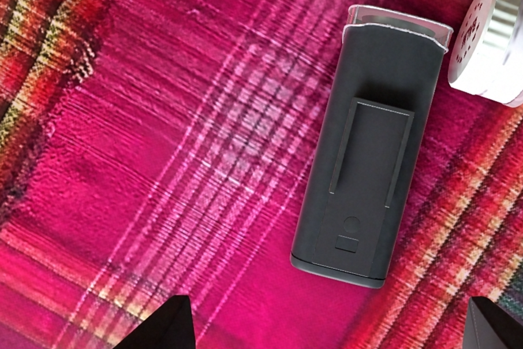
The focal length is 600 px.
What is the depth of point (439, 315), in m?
0.168
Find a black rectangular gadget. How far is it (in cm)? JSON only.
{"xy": [342, 225], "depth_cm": 14.4}
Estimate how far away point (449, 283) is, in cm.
16.7
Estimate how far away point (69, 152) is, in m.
0.167
